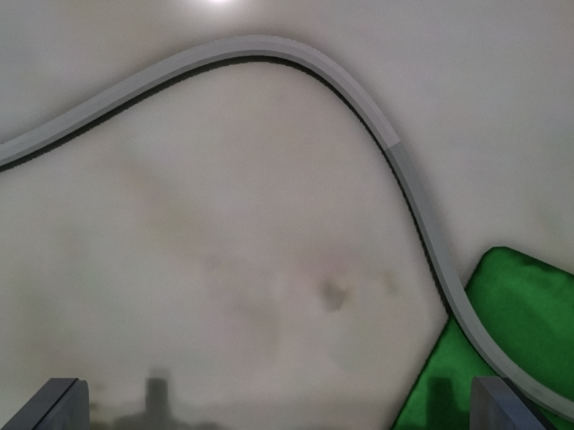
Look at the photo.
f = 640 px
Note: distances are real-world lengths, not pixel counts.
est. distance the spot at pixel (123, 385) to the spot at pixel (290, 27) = 13.1 cm
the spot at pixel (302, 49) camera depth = 20.0 cm
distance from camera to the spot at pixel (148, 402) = 21.9 cm
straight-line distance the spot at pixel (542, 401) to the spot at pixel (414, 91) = 10.7 cm
